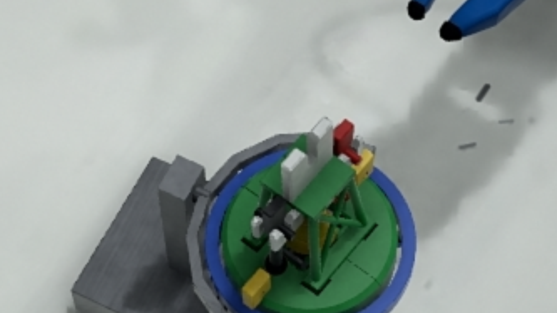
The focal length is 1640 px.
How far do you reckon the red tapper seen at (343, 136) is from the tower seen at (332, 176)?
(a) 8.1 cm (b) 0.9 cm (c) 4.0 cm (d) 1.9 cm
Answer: (d)
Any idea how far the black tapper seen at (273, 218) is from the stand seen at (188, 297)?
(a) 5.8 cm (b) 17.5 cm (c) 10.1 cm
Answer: (b)
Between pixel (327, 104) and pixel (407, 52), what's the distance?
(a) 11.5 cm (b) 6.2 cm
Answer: (b)
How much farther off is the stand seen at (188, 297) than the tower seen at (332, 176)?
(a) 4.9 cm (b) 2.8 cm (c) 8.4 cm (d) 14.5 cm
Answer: (d)
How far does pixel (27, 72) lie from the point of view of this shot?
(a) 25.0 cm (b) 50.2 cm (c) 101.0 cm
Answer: (c)
